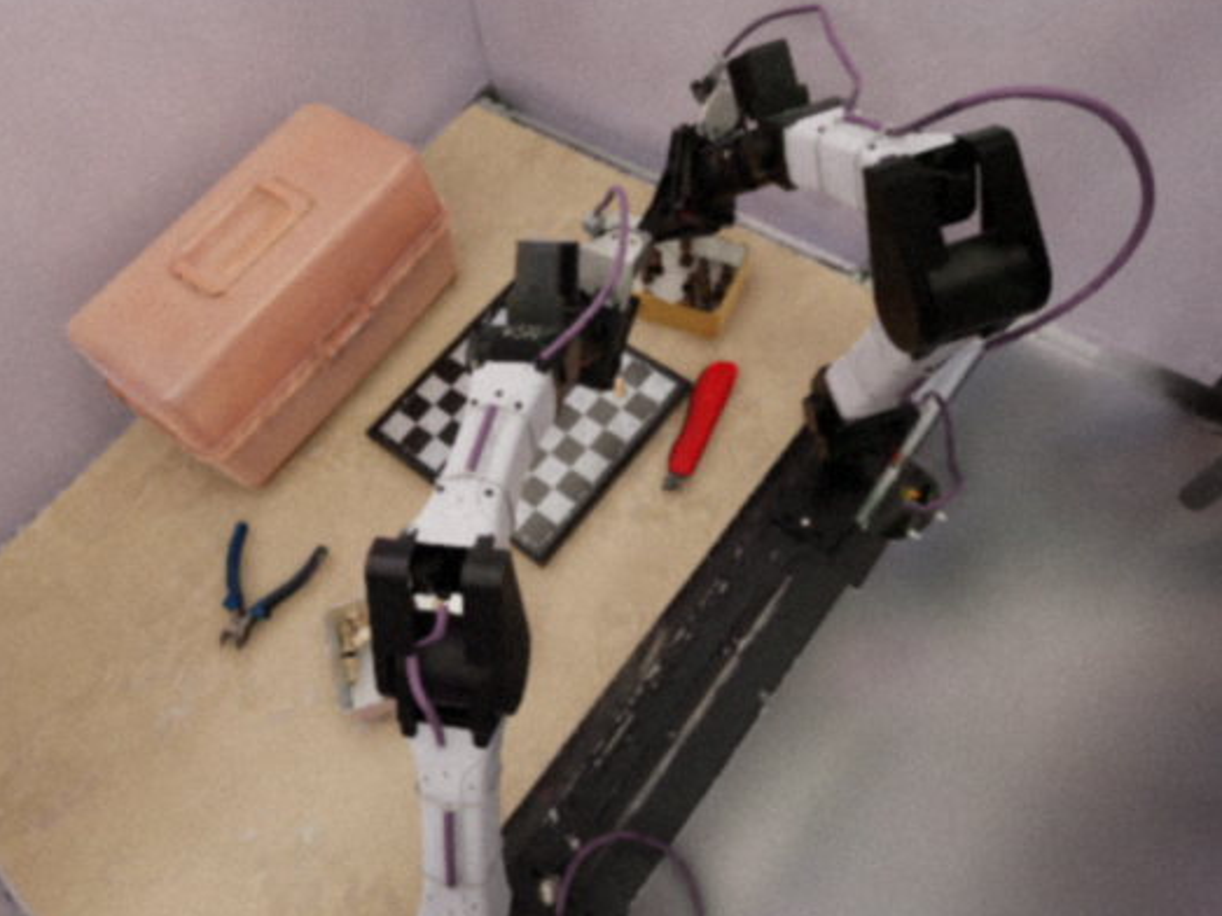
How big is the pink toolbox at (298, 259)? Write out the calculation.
True size ~ 41.9 cm
Edge pixels: (150, 422), (406, 143)
Apparent size = sqrt((406 - 150)**2 + (422 - 143)**2) = 379 px
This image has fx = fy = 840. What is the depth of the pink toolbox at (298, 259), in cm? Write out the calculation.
Depth = focal length * true size / apparent size = 840 * 41.9 / 379 = 92.9 cm
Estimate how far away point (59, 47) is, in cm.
82.8
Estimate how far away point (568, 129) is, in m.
1.27
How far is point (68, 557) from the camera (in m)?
1.02
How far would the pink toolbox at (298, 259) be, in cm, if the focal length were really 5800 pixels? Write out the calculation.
Depth = focal length * true size / apparent size = 5800 * 41.9 / 379 = 641.2 cm
